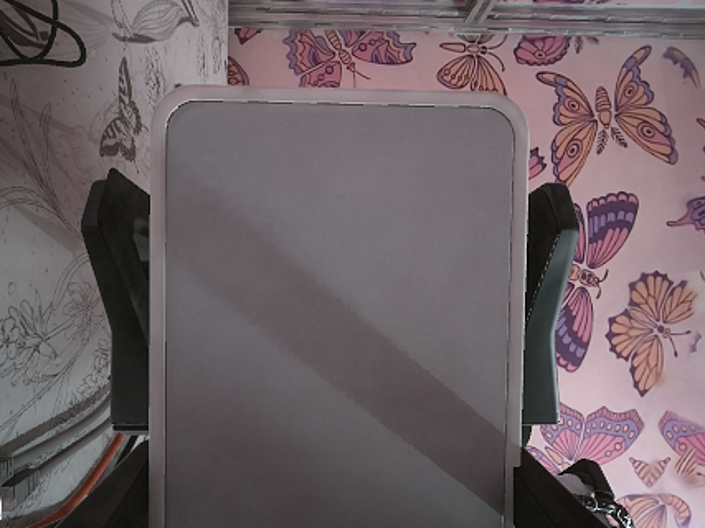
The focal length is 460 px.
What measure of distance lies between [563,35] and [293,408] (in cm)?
89.9

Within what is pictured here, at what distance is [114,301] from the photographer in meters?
0.104

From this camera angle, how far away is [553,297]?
0.108m

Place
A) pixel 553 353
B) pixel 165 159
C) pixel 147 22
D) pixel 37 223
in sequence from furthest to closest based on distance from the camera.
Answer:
pixel 147 22, pixel 37 223, pixel 553 353, pixel 165 159

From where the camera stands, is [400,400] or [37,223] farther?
[37,223]

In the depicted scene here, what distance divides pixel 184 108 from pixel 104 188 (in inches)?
1.14

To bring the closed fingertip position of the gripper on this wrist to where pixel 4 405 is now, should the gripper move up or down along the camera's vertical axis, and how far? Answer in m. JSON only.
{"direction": "down", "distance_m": 0.030}

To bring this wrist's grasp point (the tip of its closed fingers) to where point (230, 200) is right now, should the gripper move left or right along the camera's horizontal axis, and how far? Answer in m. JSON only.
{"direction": "left", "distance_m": 0.017}

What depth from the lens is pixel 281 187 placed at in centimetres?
8.0

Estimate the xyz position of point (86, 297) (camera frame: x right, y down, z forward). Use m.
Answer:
(-0.179, 0.023, 0.301)

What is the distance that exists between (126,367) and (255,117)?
0.080m

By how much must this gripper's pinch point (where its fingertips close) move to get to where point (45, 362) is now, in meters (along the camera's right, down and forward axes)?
(-0.173, 0.016, 0.162)

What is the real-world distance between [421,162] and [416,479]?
57mm

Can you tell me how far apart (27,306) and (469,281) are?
254 mm

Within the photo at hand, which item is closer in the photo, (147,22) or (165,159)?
(165,159)

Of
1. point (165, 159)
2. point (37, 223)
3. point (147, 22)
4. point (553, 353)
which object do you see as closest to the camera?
point (165, 159)

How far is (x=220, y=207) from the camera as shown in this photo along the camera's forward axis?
79mm

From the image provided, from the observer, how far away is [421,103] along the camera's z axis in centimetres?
8.1

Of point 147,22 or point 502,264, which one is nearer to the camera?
point 502,264

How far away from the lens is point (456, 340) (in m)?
0.082

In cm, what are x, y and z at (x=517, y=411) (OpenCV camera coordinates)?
(3.0, 2.7, 8.3)

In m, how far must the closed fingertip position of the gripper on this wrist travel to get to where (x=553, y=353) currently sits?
0.065

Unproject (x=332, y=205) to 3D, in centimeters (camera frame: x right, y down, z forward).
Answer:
(-0.4, -1.0, 8.0)

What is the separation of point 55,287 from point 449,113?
0.271 metres

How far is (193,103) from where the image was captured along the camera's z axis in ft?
0.256

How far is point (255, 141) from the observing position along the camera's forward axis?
0.079 m

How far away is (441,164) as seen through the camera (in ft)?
0.266
